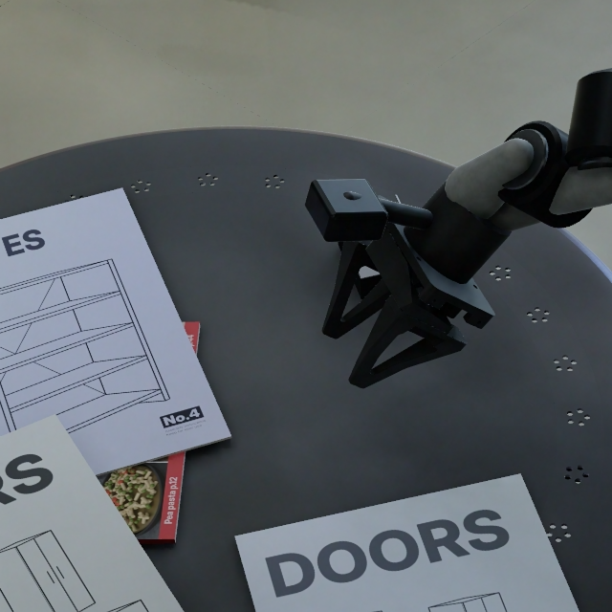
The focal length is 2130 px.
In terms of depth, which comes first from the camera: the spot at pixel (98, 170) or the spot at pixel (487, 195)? spot at pixel (487, 195)
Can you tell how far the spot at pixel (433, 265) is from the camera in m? 1.4
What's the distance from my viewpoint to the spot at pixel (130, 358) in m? 1.6
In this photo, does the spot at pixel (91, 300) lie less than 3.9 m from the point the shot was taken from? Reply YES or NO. YES
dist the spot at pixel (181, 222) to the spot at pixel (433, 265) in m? 0.3
